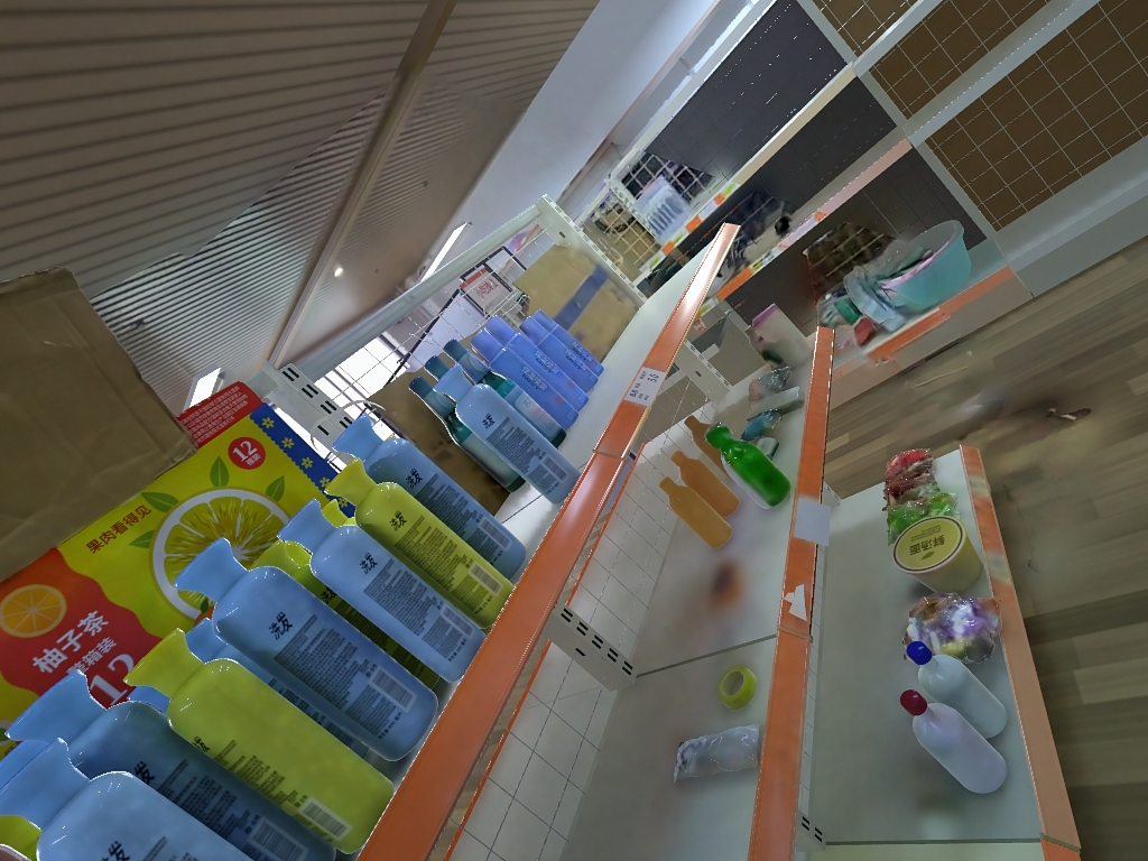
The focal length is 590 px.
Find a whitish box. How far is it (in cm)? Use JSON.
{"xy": [789, 350], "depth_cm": 133.5}
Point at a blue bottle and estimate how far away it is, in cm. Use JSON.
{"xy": [546, 472], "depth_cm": 64.3}
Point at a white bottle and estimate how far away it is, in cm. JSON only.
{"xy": [988, 772], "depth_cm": 86.1}
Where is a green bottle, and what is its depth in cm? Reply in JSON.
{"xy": [755, 462], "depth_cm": 95.7}
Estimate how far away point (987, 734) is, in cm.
92.3
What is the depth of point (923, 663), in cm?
91.5
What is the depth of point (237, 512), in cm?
68.3
